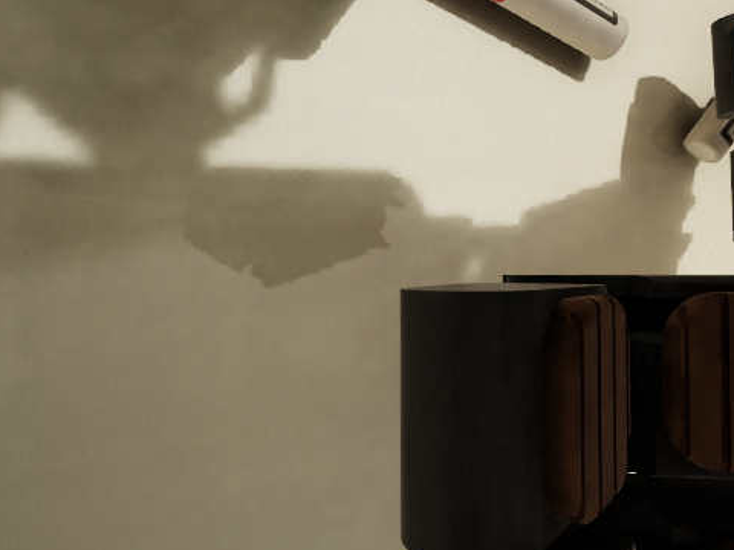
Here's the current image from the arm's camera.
What is the depth value of the spot at [719, 501]?
[A] 3.7 cm
[B] 6.3 cm
[C] 2.2 cm
[D] 1.3 cm
B
So which is further, the spot at [494, 423] or the spot at [708, 494]?
[A] the spot at [708, 494]
[B] the spot at [494, 423]
A
How far away does the spot at [424, 342] sit from the point where this was shot?
[A] 2.5 cm
[B] 13.0 cm
[C] 4.3 cm
[D] 7.5 cm
C
Camera distance of the spot at [731, 368]?
[A] 3.8 cm
[B] 5.6 cm
[C] 1.7 cm
[D] 2.6 cm
B
Depth estimate for the spot at [421, 336], please.
[A] 4.3 cm
[B] 2.8 cm
[C] 1.8 cm
A
what is distance of the spot at [494, 434] to the camera
[A] 1.9 cm
[B] 4.1 cm
[C] 2.8 cm
B
I need the actual distance from the spot at [708, 494] to the spot at [424, 342], not the on-screen one.
[A] 4.5 cm
[B] 7.0 cm
A
